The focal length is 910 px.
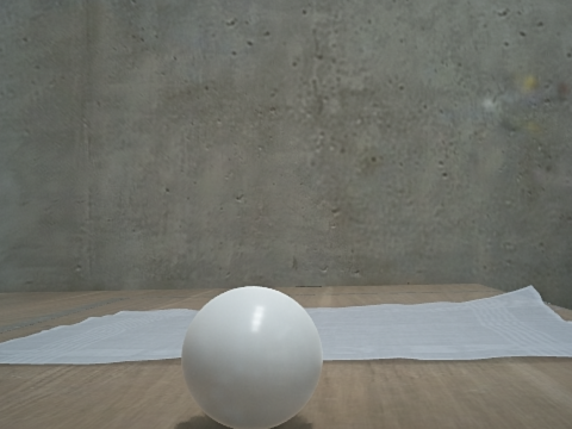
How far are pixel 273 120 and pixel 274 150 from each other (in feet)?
0.150

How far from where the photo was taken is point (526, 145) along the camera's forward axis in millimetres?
1362

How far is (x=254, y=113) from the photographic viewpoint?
1385mm

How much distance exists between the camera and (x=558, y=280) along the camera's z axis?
1.351 m

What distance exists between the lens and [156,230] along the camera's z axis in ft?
4.544

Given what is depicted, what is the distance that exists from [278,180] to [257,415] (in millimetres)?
1105

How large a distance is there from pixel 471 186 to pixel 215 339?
112.8 cm

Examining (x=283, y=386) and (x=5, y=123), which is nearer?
(x=283, y=386)

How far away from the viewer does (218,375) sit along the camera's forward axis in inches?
10.88

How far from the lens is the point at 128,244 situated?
1.386 metres

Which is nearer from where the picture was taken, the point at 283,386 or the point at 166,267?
the point at 283,386

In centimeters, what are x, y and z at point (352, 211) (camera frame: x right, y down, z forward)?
(10.0, -0.4, 137.1)

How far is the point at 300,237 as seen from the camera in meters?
1.373

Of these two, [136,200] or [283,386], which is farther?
[136,200]

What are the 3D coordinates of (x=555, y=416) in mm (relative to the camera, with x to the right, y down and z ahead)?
(93, 69, 312)

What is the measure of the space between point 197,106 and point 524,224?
1.725 feet

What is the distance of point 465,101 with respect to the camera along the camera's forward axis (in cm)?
136.9
